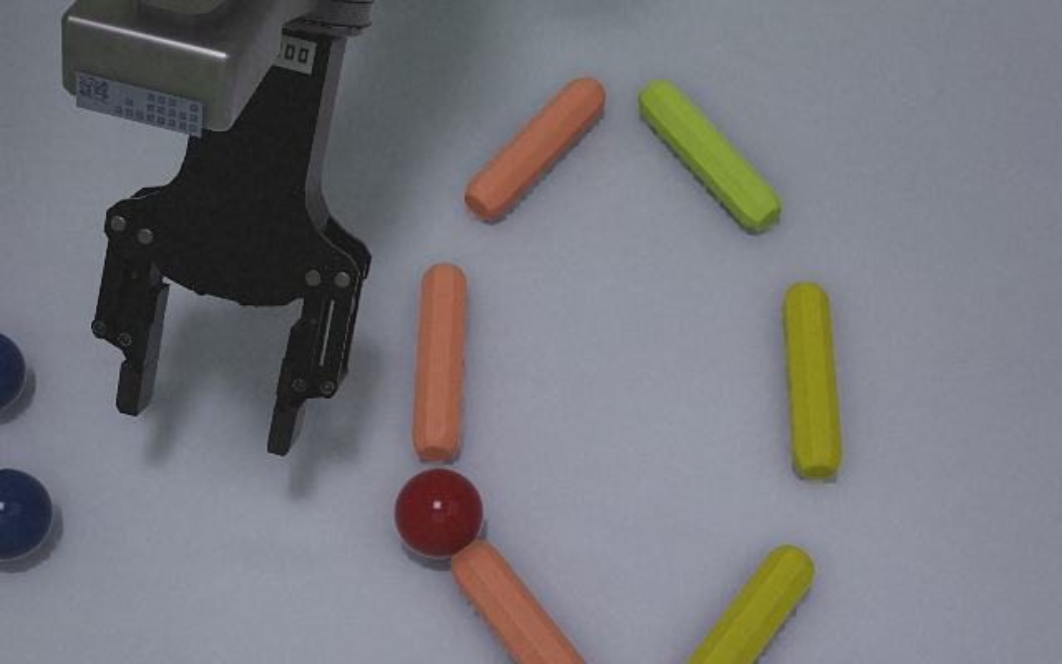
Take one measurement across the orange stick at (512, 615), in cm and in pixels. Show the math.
Actual size ≈ 2.0 cm
Opposite edges: (493, 630), (535, 597)
Size in pixels = √((535 − 493)² + (630 − 597)²) = 53 px
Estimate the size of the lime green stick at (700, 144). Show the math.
Actual size ≈ 8.5 cm
Opposite edges: (645, 86), (773, 222)
Size in pixels = √((773 − 645)² + (222 − 86)²) = 187 px
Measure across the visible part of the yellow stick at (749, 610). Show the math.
Actual size ≈ 1.9 cm
Opposite edges: (734, 599), (776, 630)
Size in pixels = √((776 − 734)² + (630 − 599)²) = 52 px
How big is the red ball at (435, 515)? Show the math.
Actual size ≈ 3.3 cm
Opposite edges: (406, 545), (470, 481)
Size in pixels = √((470 − 406)² + (545 − 481)²) = 91 px
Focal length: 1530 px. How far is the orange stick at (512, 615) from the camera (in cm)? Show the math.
Depth = focal length × actual size / size in pixels = 1530 × 2.0 / 53 = 57.7 cm
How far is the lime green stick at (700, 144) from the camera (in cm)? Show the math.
Depth = focal length × actual size / size in pixels = 1530 × 8.5 / 187 = 69.5 cm
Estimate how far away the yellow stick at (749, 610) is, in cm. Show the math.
Depth = focal length × actual size / size in pixels = 1530 × 1.9 / 52 = 55.9 cm
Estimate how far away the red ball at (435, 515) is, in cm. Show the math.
Depth = focal length × actual size / size in pixels = 1530 × 3.3 / 91 = 55.5 cm
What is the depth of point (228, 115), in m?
0.391
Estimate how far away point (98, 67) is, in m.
0.386
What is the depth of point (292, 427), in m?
0.544
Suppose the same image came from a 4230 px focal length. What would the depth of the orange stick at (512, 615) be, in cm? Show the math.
Depth = focal length × actual size / size in pixels = 4230 × 2.0 / 53 = 159.6 cm
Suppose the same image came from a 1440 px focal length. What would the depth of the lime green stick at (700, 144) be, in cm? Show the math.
Depth = focal length × actual size / size in pixels = 1440 × 8.5 / 187 = 65.5 cm
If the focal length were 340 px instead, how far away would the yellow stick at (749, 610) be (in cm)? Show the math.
Depth = focal length × actual size / size in pixels = 340 × 1.9 / 52 = 12.4 cm
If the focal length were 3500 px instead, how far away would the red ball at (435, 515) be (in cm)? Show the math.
Depth = focal length × actual size / size in pixels = 3500 × 3.3 / 91 = 126.9 cm
